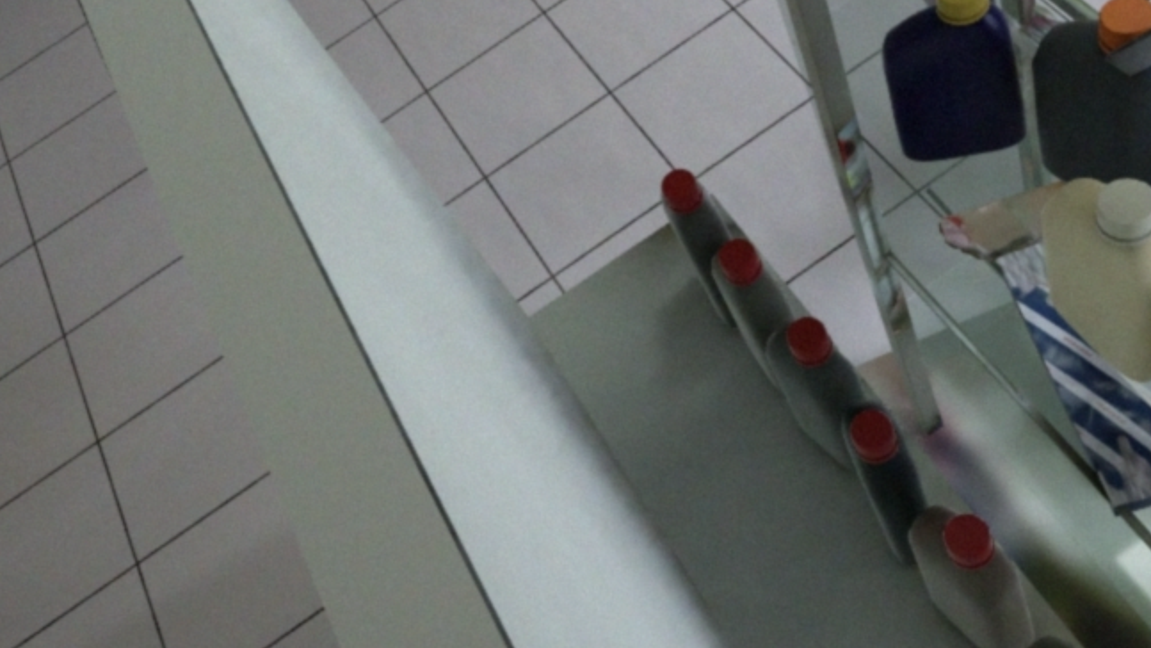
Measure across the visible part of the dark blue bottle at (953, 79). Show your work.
Physical span ≈ 11.7 cm
Endpoints: (887, 92), (1017, 68)
Span in pixels = √((1017 - 887)² + (92 - 68)²) = 132 px
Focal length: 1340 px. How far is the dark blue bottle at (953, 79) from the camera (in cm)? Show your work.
Depth = focal length · physical span / span in pixels = 1340 · 11.7 / 132 = 118.8 cm
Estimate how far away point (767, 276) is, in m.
1.405
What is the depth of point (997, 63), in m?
1.202
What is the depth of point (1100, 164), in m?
1.195
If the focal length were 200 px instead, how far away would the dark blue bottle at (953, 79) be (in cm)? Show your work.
Depth = focal length · physical span / span in pixels = 200 · 11.7 / 132 = 17.7 cm
